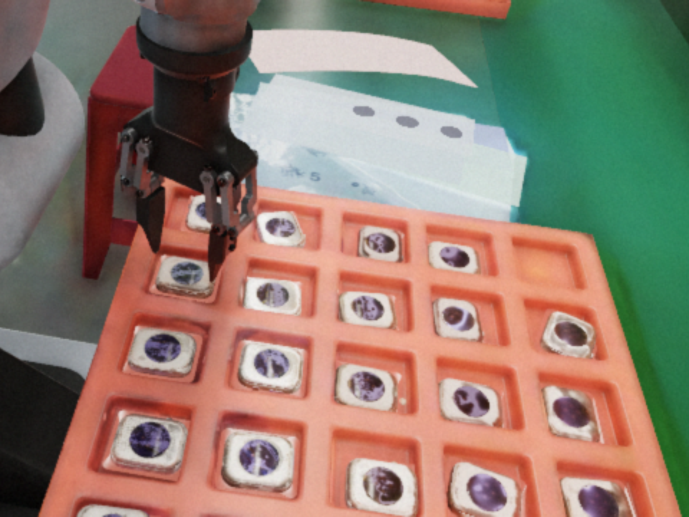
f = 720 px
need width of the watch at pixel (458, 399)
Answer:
0.047 meters
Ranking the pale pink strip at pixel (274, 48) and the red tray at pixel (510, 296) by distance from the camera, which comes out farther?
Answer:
the pale pink strip
